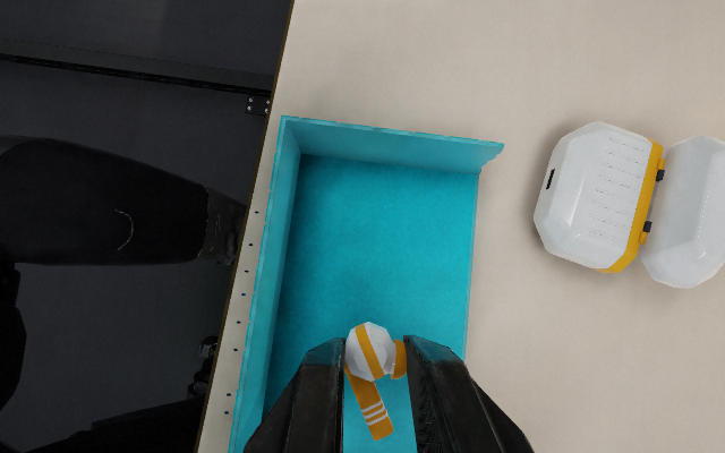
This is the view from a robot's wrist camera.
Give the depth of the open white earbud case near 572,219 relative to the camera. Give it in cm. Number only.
12.1

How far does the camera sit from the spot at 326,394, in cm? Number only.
6.1

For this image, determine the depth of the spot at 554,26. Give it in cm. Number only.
15.4

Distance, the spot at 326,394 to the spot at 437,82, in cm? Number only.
13.4

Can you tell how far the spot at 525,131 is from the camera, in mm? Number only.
148

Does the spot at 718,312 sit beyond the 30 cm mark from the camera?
no

